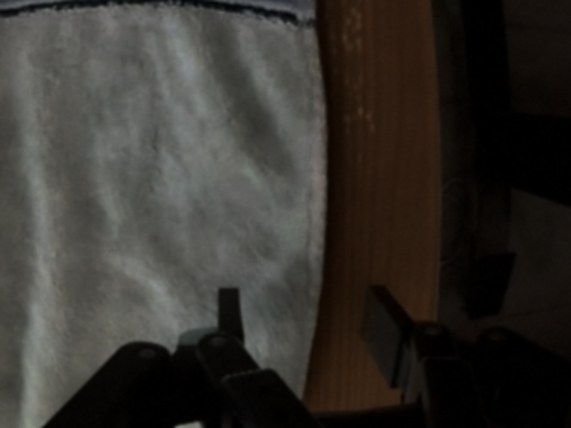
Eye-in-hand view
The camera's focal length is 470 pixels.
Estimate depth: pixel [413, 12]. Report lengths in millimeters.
I'd estimate 172 mm.
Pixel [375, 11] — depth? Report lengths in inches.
Pixel [375, 11] sits about 6.7 in away.
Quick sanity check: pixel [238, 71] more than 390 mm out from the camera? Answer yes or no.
no
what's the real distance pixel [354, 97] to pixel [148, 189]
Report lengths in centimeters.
It's about 8.5 cm.
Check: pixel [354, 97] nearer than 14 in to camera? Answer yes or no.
yes
